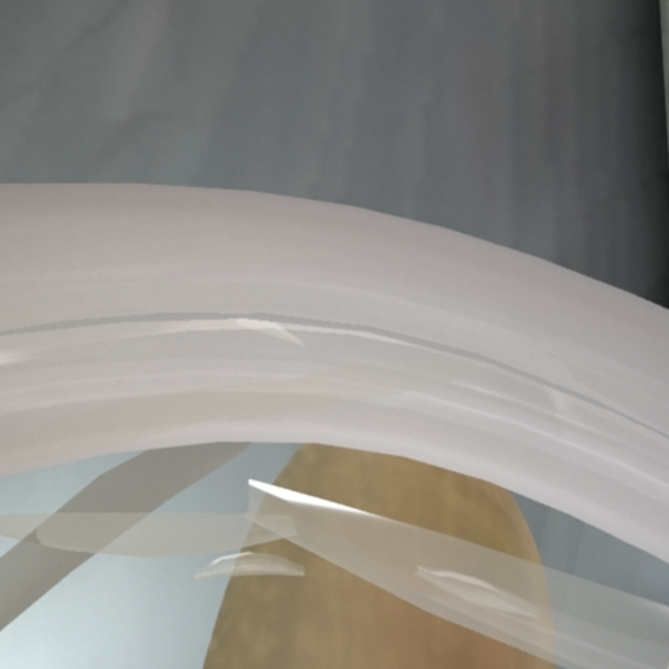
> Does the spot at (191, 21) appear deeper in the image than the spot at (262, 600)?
yes
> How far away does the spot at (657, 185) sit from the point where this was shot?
Looks like 0.261 m.
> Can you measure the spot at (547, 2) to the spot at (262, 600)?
Estimated: 0.219 m.
